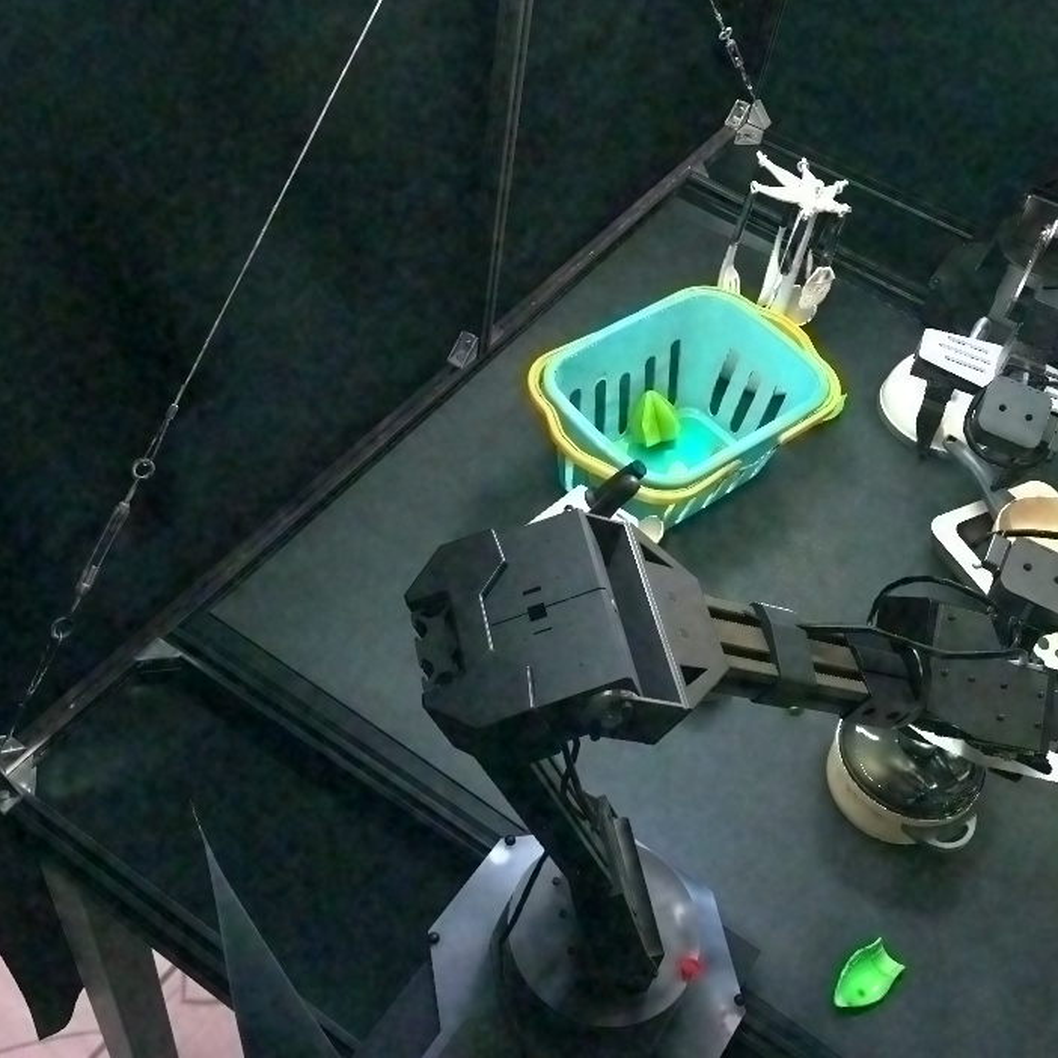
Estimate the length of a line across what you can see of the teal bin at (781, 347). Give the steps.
Real size ≈ 26.3 cm
Edge pixels: (557, 463), (812, 345)
Size in pixels = √((812 - 557)² + (463 - 345)²) = 281 px
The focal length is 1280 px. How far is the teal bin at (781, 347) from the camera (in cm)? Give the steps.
Distance from the camera = focal length · real size / size in pixels = 1280 · 26.3 / 281 = 119.8 cm
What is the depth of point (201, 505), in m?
1.011
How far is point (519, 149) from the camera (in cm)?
118.3
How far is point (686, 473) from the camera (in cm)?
105.8
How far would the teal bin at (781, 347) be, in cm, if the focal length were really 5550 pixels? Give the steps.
Distance from the camera = focal length · real size / size in pixels = 5550 · 26.3 / 281 = 519.4 cm
